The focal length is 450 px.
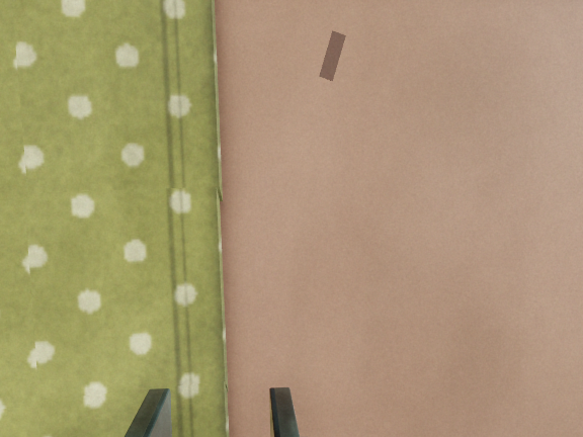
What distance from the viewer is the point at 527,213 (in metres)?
0.210

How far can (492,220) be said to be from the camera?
20.6 centimetres

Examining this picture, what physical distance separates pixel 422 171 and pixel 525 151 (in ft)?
0.161

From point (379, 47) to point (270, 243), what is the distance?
9.2 cm

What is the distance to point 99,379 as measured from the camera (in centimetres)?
17.0

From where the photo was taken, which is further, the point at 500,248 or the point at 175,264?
the point at 500,248

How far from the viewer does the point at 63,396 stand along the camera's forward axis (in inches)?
6.61

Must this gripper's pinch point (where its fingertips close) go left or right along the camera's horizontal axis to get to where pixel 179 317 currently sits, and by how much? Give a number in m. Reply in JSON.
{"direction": "left", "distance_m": 0.020}

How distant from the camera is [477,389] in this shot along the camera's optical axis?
0.211 meters

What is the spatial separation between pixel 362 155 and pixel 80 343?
0.440 ft

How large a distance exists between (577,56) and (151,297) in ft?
0.690

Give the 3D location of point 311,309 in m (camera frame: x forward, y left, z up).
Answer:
(0.192, -0.008, -0.038)

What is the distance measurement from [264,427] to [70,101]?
0.494ft

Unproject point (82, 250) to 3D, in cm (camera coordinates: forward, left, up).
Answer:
(16.6, 7.8, -1.2)

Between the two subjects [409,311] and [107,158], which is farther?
[409,311]

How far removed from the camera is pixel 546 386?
0.716 ft

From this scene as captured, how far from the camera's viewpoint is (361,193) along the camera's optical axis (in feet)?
0.632

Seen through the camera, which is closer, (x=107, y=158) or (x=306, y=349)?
(x=107, y=158)

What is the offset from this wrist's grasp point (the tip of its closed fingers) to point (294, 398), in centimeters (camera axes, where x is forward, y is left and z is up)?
(4.1, -2.5, -0.9)

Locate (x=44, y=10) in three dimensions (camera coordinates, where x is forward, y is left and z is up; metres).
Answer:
(0.157, 0.088, 0.074)

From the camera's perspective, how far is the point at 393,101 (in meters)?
0.193

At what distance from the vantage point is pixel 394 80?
192 millimetres

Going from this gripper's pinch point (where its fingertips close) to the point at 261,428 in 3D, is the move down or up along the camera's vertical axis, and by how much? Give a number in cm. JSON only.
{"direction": "down", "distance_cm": 2.1}

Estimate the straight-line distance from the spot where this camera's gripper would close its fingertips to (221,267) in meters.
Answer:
0.055

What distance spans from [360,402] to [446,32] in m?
0.161
